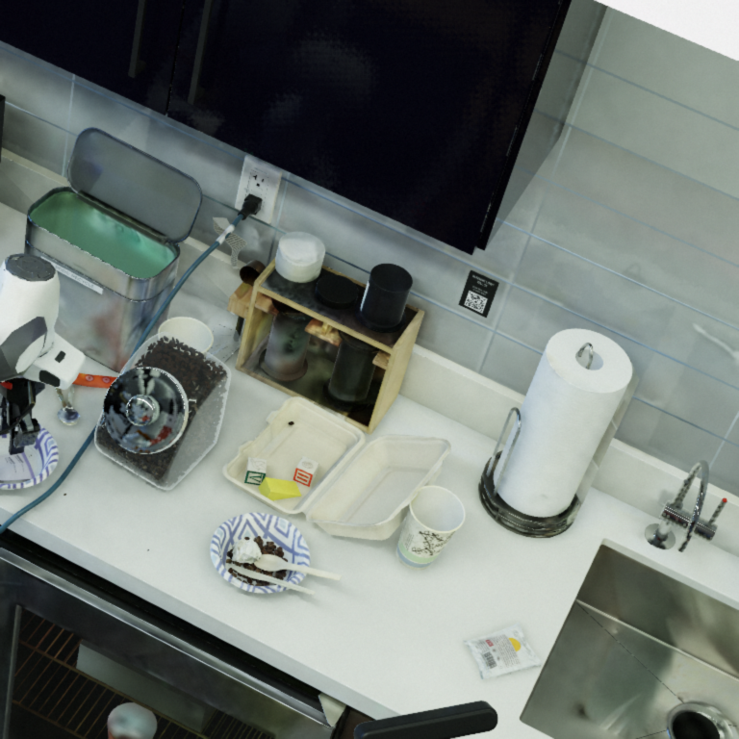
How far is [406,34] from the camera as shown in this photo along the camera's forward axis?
2.003m

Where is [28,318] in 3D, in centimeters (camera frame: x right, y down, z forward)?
(-45.7, -6.9, 219.1)

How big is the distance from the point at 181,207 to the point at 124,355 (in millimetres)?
262

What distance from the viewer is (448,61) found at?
2.001 m

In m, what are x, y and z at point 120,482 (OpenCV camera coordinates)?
(-0.385, 0.175, 2.529)

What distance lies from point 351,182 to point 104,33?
15.32 inches

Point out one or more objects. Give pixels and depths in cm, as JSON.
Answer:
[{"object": "bowl", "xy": [234, 532], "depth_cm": 248.0}, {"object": "white packet", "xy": [507, 648], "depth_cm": 244.7}, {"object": "paper cup", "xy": [430, 536], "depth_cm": 245.8}, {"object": "wooden organizer", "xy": [263, 283], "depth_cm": 263.6}, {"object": "white paper towel roll", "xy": [585, 400], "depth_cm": 243.5}, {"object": "beige food container", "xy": [387, 464], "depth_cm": 266.2}]

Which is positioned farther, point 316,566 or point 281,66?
point 316,566

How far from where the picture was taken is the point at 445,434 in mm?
2759

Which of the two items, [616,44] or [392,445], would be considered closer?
[616,44]

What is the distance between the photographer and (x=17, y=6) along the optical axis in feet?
7.302

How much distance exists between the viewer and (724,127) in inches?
89.84

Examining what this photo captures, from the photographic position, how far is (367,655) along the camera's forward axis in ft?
7.860

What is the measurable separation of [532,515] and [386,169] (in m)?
0.728

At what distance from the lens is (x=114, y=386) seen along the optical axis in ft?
8.010

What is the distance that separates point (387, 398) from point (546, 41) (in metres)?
0.899

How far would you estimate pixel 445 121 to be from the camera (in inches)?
80.89

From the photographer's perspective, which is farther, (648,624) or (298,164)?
(648,624)
